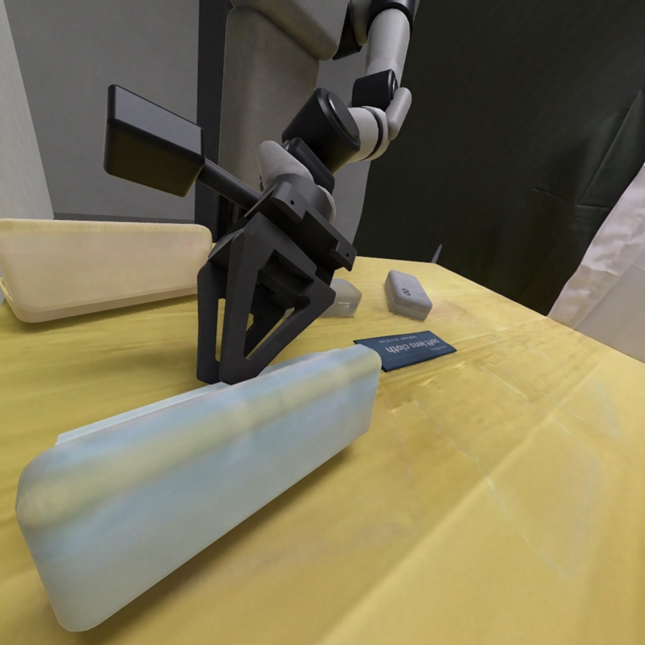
1. Camera-to-blue glasses case seen at (79, 539) range?
~3 inches
2. Figure out whether the grey glasses case seen at (402, 289) or the dark blue cloth seen at (413, 351) is nearer the camera.
the dark blue cloth
3. Compare the depth of the beige glasses case seen at (100, 267) and the surface at (386, 281); which is closer to the camera?
the beige glasses case seen at (100, 267)
4. Please tell me whether the surface at (200, 497) or the surface at (46, 483) is farther from the camera.
the surface at (200, 497)
5. Can you see whether the surface at (126, 144) or the surface at (256, 120) is farther from the camera?
the surface at (256, 120)
6. depth from camera for the surface at (325, 313)
~14 inches
7. i need the depth for the surface at (169, 492)
~3 inches
